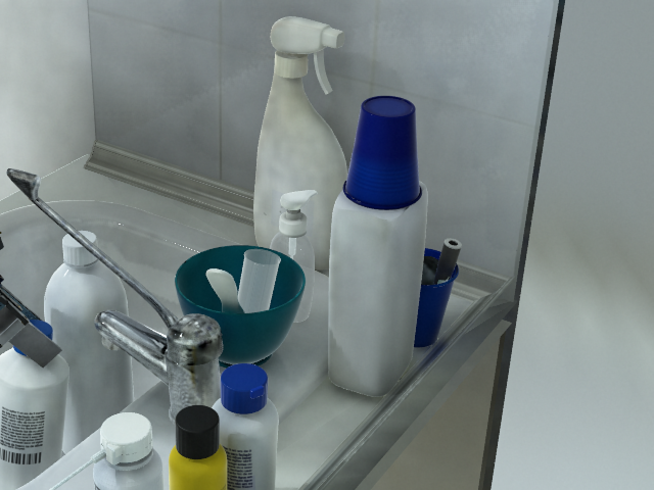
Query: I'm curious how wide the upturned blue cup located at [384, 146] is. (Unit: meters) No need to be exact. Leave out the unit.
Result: 0.06
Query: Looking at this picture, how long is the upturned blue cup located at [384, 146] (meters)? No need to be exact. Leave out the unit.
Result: 0.10
